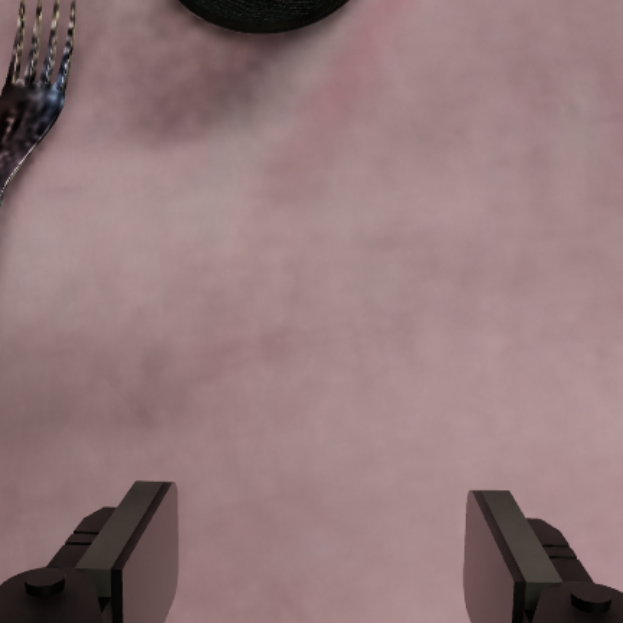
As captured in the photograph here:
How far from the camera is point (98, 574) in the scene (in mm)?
114

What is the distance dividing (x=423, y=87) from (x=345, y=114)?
0.094 feet

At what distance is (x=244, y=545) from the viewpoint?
25.8cm

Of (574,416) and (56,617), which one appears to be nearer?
(56,617)

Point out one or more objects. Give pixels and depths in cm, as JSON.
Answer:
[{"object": "fork", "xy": [25, 126], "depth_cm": 29.4}]

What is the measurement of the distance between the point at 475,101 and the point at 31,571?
8.91 inches

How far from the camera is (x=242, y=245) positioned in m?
0.281

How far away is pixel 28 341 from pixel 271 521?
10.1 cm

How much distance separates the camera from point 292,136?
0.289 metres

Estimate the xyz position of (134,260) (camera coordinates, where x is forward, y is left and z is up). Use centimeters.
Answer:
(28.2, 6.0, 1.7)

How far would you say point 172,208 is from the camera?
0.938 ft

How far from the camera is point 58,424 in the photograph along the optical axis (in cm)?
27.1

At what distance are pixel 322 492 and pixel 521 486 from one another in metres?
0.061

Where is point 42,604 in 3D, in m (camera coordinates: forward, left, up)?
(0.103, 0.033, -0.036)

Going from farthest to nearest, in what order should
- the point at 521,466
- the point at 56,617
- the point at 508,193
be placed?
the point at 508,193
the point at 521,466
the point at 56,617

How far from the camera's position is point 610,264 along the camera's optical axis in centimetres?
27.1

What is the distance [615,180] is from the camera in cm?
27.7

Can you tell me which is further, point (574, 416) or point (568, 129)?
point (568, 129)
